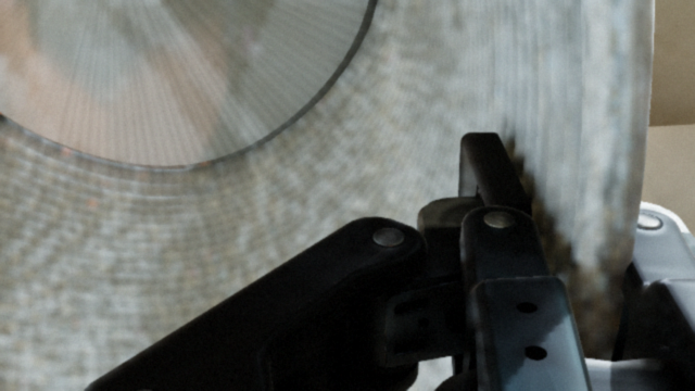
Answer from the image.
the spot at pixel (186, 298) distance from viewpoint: 413 millimeters
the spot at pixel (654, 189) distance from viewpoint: 1878 millimeters
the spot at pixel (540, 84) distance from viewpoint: 130 millimeters
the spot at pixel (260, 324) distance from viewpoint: 100 millimeters
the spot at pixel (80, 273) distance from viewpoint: 436 millimeters
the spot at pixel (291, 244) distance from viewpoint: 403 millimeters
